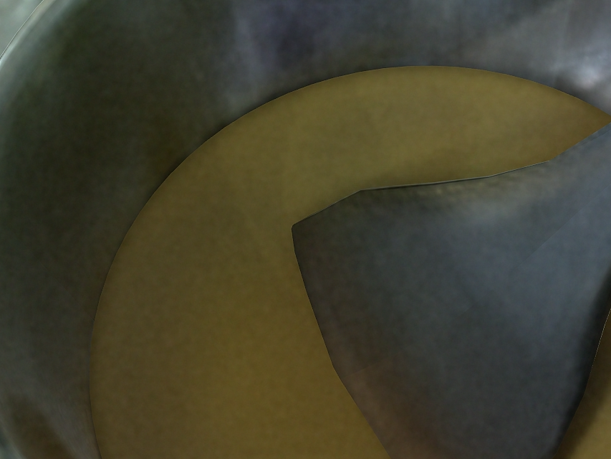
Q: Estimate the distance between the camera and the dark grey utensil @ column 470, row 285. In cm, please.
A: 47.6
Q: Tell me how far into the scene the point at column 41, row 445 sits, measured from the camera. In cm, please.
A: 44.2
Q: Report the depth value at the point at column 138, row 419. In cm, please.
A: 48.2
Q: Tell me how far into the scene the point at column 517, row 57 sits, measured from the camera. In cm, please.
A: 51.1
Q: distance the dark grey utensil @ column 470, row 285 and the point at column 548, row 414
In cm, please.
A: 3.2
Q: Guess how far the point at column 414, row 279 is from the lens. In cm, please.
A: 48.2
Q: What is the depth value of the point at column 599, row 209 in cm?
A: 46.2
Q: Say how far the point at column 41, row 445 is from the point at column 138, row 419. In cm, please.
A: 4.3
